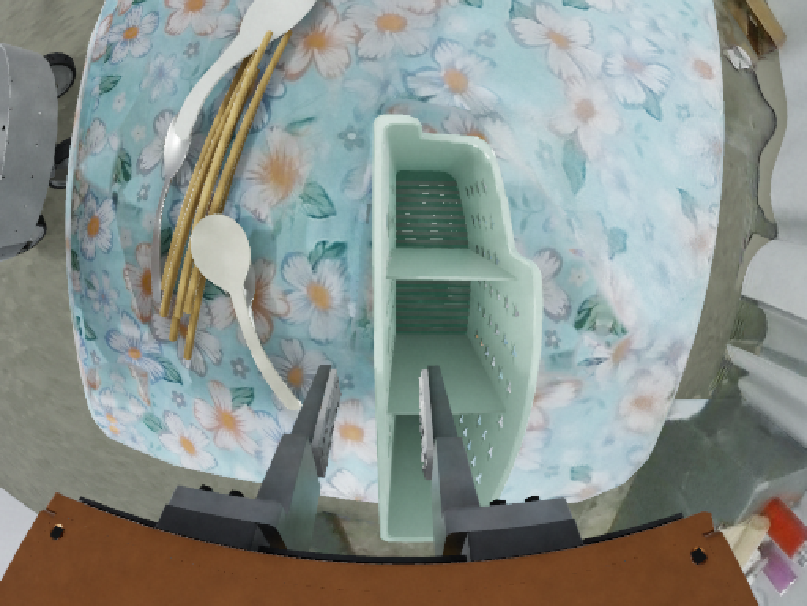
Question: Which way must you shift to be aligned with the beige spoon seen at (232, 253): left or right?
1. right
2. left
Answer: 2

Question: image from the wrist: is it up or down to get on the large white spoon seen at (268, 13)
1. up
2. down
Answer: 1

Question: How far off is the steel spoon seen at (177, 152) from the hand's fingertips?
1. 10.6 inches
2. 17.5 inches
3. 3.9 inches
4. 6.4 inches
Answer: 1

